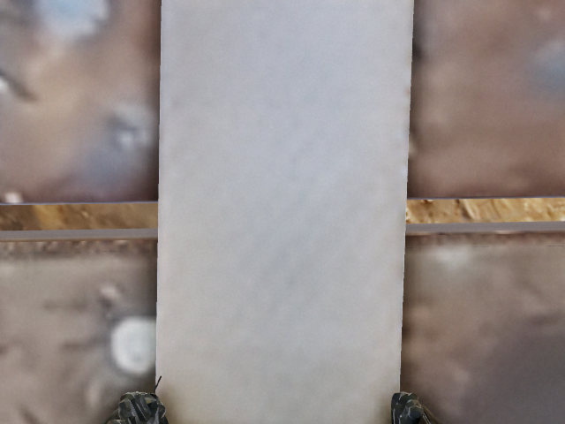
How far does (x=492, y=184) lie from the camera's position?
0.098m

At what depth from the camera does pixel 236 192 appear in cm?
9.5

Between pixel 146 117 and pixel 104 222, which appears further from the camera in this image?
pixel 104 222

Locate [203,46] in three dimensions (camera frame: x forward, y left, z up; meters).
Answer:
(0.094, 0.011, 0.024)

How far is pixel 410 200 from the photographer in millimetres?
802

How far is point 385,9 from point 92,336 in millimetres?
66

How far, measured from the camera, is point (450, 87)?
9.7 centimetres

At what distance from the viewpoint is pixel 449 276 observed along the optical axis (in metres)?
0.099

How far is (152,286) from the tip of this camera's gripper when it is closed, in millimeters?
29

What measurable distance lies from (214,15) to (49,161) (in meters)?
0.033

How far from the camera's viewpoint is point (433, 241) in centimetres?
9.9

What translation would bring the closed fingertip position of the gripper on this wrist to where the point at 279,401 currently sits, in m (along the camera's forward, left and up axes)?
(-0.001, -0.001, 0.004)

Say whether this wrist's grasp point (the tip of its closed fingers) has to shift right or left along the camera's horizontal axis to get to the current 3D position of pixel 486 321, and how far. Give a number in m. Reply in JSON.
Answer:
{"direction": "right", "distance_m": 0.032}

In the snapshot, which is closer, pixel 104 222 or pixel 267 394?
pixel 267 394

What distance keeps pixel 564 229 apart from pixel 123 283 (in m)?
0.069

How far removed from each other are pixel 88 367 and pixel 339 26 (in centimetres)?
6.4

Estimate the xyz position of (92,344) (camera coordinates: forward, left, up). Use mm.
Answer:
(101, 30, -21)

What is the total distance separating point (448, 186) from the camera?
9.8 cm

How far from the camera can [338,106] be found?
0.309 feet

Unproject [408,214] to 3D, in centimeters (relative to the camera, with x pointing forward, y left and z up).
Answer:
(80.5, -15.6, -0.3)

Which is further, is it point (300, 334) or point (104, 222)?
point (104, 222)

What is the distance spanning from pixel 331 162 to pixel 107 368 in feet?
0.156

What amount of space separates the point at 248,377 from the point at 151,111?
43 mm

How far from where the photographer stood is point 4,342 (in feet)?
0.334
